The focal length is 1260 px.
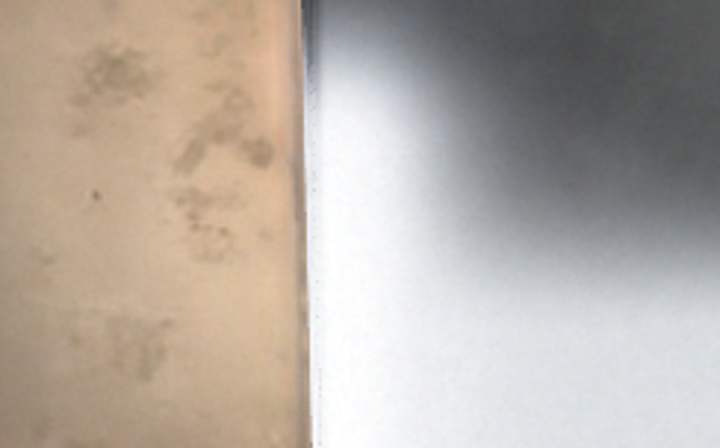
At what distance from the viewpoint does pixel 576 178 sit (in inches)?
5.86

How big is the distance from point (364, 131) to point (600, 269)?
1.35 inches

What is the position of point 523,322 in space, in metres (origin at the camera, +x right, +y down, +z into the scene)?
(0.020, 0.012, 0.156)

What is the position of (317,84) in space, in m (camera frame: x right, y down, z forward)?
(-0.005, -0.016, 0.144)

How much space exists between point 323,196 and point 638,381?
4.7 centimetres

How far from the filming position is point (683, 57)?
14.3 cm

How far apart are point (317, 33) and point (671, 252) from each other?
5.1 cm

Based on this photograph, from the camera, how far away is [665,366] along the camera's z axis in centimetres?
15.9

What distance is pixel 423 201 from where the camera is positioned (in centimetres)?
14.9

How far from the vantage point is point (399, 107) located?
0.475ft

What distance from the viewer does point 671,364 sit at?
0.16m

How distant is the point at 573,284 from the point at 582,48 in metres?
0.03

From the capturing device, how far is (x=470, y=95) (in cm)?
14.4

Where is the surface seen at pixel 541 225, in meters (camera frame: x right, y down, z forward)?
(0.022, 0.000, 0.151)

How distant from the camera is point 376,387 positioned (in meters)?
0.16

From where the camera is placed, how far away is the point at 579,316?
0.16 m
